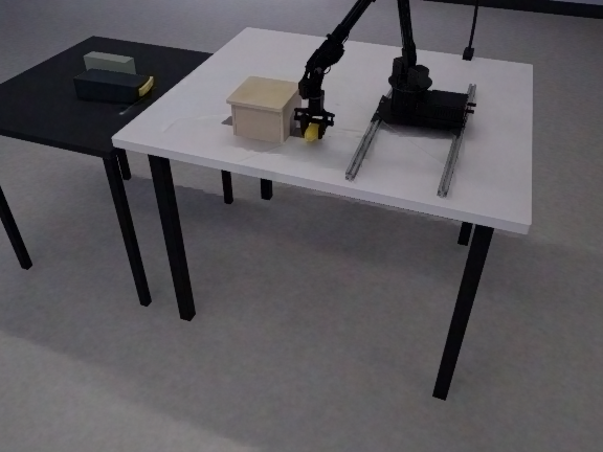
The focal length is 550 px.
Operator: How far off is the dark navy box at (96, 82) from whoever took this picture? Use a full sentence.
Robot: The dark navy box at (96, 82) has a depth from the camera of 170 cm.
Operator: How far off is the wooden drawer box at (257, 118) from whoever took this picture? Use a full sentence.
Robot: The wooden drawer box at (257, 118) has a depth from the camera of 137 cm.
Operator: How far off is the spot at pixel (592, 215) from whoever took this picture? Use a full sentence.
Robot: The spot at pixel (592, 215) has a depth from the camera of 235 cm.
Operator: How far off is the spot at pixel (354, 125) from whoever took this picture? Use a full sentence.
Robot: The spot at pixel (354, 125) has a depth from the camera of 147 cm.
Operator: How far off is the spot at pixel (56, 296) from whoever took this picture? Use a full sentence.
Robot: The spot at pixel (56, 296) has a depth from the camera of 196 cm.
Operator: How far off is the spot at pixel (60, 447) from whoever took this picture? Use a full sentence.
Robot: The spot at pixel (60, 447) has a depth from the camera of 151 cm.
Operator: please estimate depth for the spot at pixel (217, 339)
Use a full sentence.
Robot: The z-distance from the camera to the spot at pixel (217, 339) is 181 cm.
Operator: Give an estimate of the distance between the dark navy box at (96, 82) and the wooden drawer box at (257, 118). Use a full sentence.
Robot: The dark navy box at (96, 82) and the wooden drawer box at (257, 118) are 65 cm apart.
